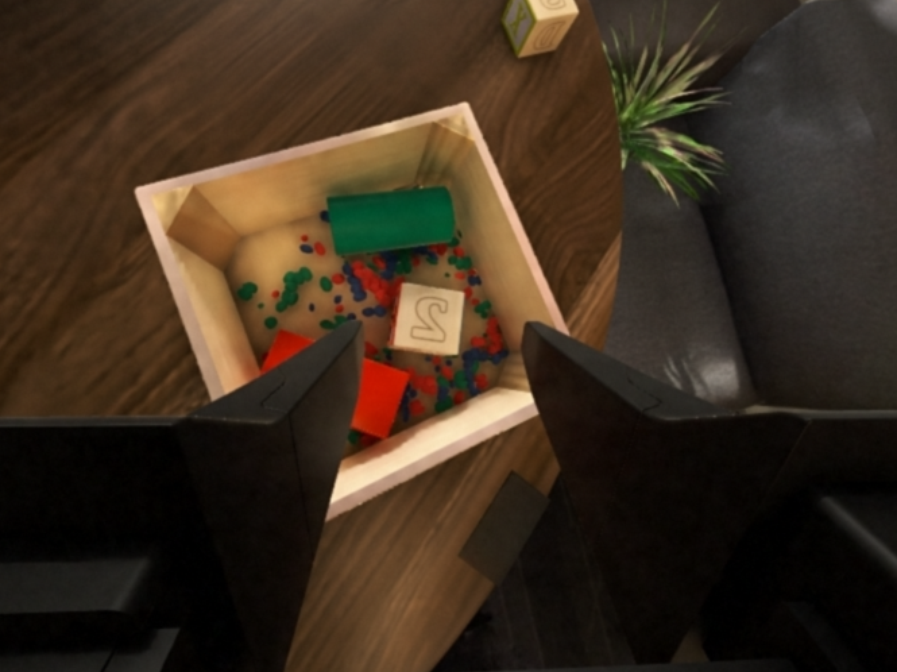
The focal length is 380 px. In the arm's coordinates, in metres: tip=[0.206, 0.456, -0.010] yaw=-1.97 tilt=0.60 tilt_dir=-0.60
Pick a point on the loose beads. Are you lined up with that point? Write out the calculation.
Loose beads: at (382, 296)
Going straight down, the gripper lands at: (416, 345)
Error right in the picture ≈ -0.014 m
Error up in the picture ≈ 0.026 m
Picture right, in the arm's axes = (cos(yaw), sin(yaw)) = (cos(-1.97), sin(-1.97)) = (-0.389, -0.921)
Picture up, in the arm's axes = (-sin(yaw), cos(yaw)) = (0.921, -0.389)
Move = error right × picture right + error up × picture up = -0.014 × (-0.389, -0.921) + 0.026 × (0.921, -0.389) = (0.029, 0.003) m
Target = tip + move = (0.206, 0.456) + (0.029, 0.003) = (0.235, 0.459) m
Distance to move = √(0.029² + 0.003²) = 0.029 m
Lined up (within 0.02 m)? 0.029 ≥ 0.02, so no
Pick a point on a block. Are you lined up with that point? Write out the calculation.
Block: at (421, 309)
Going straight down, the gripper lands at: (416, 345)
Error right in the picture ≈ 0.002 m
Error up in the picture ≈ 0.016 m
Picture right, in the arm's axes = (cos(yaw), sin(yaw)) = (cos(-1.97), sin(-1.97)) = (-0.389, -0.921)
Picture up, in the arm's axes = (-sin(yaw), cos(yaw)) = (0.921, -0.389)
Move = error right × picture right + error up × picture up = 0.002 × (-0.389, -0.921) + 0.016 × (0.921, -0.389) = (0.014, -0.008) m
Target = tip + move = (0.206, 0.456) + (0.014, -0.008) = (0.220, 0.448) m
Distance to move = √(0.014² + (-0.008)²) = 0.016 m
Lined up (within 0.02 m)? 0.016 < 0.02, so yes
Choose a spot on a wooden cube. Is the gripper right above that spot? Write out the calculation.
Wooden cube: at (529, 31)
Going straight down, the gripper lands at: (416, 345)
Error right in the picture ≈ 0.069 m
Error up in the picture ≈ 0.187 m
Picture right, in the arm's axes = (cos(yaw), sin(yaw)) = (cos(-1.97), sin(-1.97)) = (-0.389, -0.921)
Picture up, in the arm's axes = (-sin(yaw), cos(yaw)) = (0.921, -0.389)
Move = error right × picture right + error up × picture up = 0.069 × (-0.389, -0.921) + 0.187 × (0.921, -0.389) = (0.145, -0.136) m
Target = tip + move = (0.206, 0.456) + (0.145, -0.136) = (0.351, 0.320) m
Distance to move = √(0.145² + (-0.136)²) = 0.199 m
Lined up (within 0.02 m)? 0.199 ≥ 0.02, so no
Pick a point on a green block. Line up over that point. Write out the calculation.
Green block: at (351, 232)
Going straight down, the gripper lands at: (416, 345)
Error right in the picture ≈ -0.031 m
Error up in the picture ≈ 0.052 m
Picture right, in the arm's axes = (cos(yaw), sin(yaw)) = (cos(-1.97), sin(-1.97)) = (-0.389, -0.921)
Picture up, in the arm's axes = (-sin(yaw), cos(yaw)) = (0.921, -0.389)
Move = error right × picture right + error up × picture up = -0.031 × (-0.389, -0.921) + 0.052 × (0.921, -0.389) = (0.060, 0.008) m
Target = tip + move = (0.206, 0.456) + (0.060, 0.008) = (0.266, 0.464) m
Distance to move = √(0.060² + 0.008²) = 0.061 m
Lined up already (within 0.02 m)? 0.061 ≥ 0.02, so no
